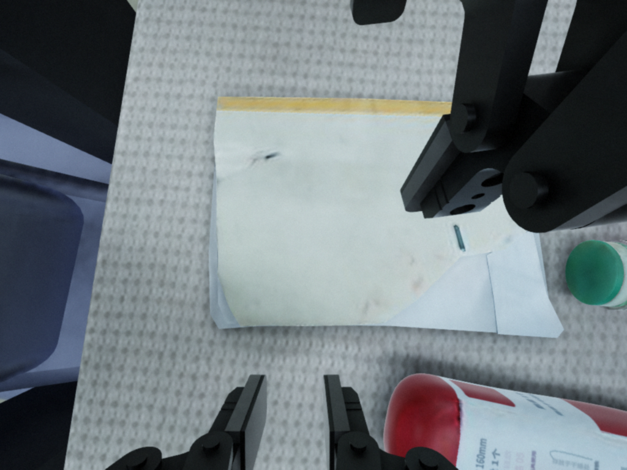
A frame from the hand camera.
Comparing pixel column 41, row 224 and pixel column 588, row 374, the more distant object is pixel column 41, row 224.
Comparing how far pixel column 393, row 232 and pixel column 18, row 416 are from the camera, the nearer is pixel column 393, row 232.
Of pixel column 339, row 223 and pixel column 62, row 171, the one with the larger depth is pixel column 62, row 171.
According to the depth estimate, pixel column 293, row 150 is 7.0 inches from the camera.
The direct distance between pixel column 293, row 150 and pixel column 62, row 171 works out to 23.9 inches.
